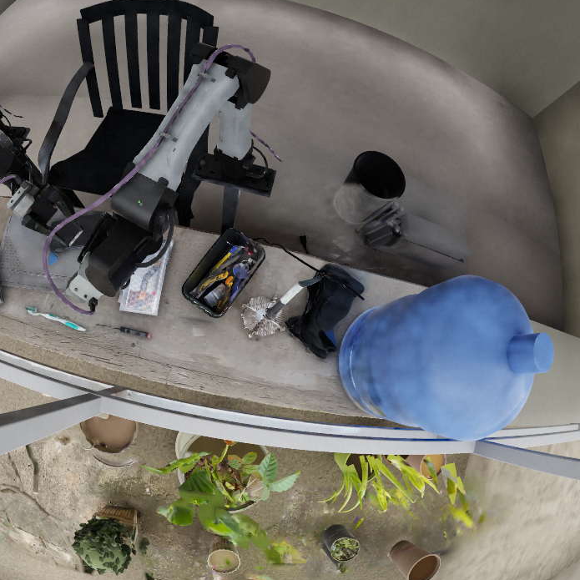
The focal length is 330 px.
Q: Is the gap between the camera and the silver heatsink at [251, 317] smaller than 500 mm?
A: No
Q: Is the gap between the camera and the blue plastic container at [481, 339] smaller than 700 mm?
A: Yes
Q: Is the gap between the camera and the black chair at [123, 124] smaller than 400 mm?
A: No
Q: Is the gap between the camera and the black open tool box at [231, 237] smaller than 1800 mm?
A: Yes
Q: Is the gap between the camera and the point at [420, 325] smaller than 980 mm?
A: Yes
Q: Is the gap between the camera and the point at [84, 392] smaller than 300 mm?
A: No
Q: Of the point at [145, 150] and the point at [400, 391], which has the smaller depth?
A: The point at [145, 150]
